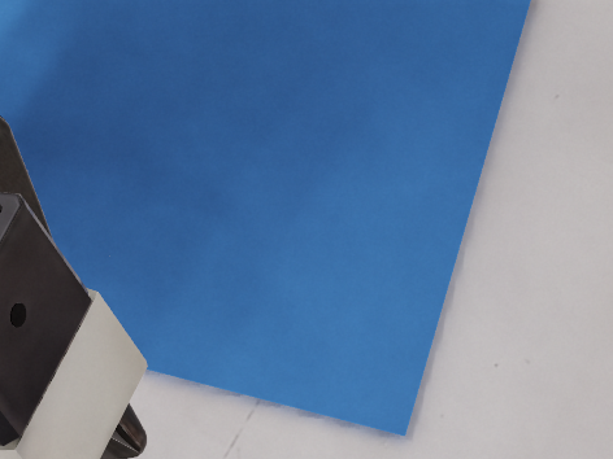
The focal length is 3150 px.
A string stretched from the surface at x=148, y=315 to the surface at x=350, y=100 would measure 3.7 inches.
From the surface at x=553, y=282 to the surface at x=137, y=118 it is 5.0 inches.
Going straight from the surface at x=317, y=224 to the surface at x=170, y=1 covers 3.5 inches.
The distance from the camera to the surface at x=317, y=224 is 34.6 inches.
